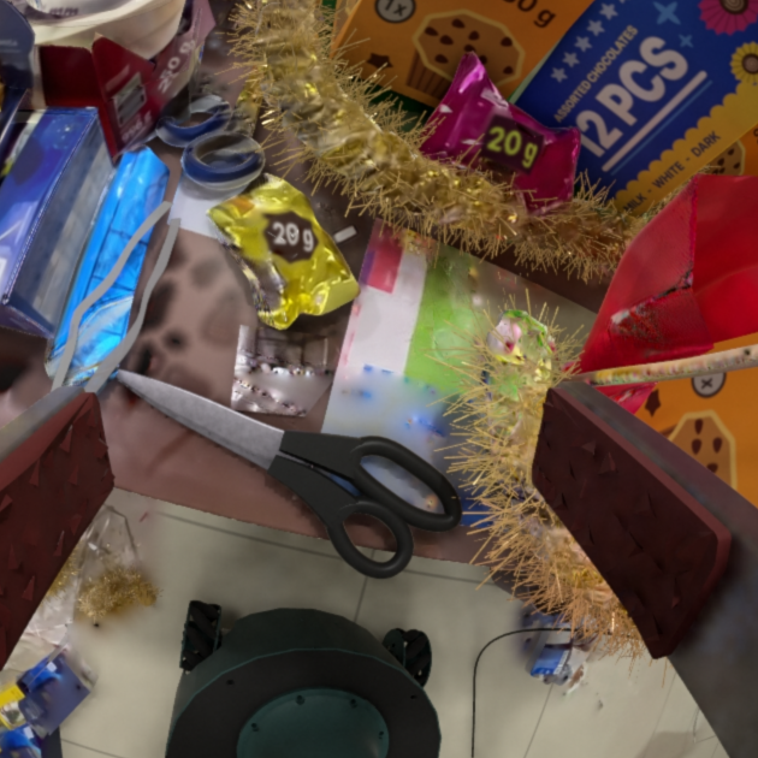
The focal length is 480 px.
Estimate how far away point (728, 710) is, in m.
0.027
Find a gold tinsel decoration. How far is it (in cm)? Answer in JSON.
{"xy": [307, 99], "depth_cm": 17.6}
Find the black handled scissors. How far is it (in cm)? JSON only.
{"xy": [294, 459], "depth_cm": 22.0}
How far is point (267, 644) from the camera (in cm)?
68.0
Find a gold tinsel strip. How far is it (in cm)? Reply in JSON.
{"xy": [513, 416], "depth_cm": 18.1}
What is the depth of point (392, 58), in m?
0.183
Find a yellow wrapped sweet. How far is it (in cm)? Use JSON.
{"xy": [277, 250], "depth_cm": 21.1}
